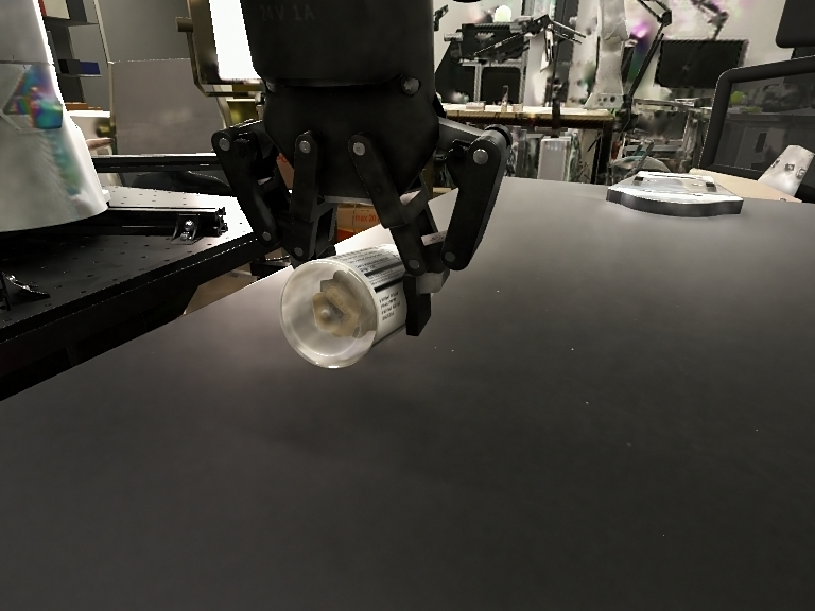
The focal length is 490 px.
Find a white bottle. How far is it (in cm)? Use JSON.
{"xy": [361, 308], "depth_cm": 21.1}
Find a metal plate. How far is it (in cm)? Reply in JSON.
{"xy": [669, 196], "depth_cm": 73.3}
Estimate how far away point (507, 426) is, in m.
0.269
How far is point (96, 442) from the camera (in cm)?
25.4
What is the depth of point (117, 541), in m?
0.200
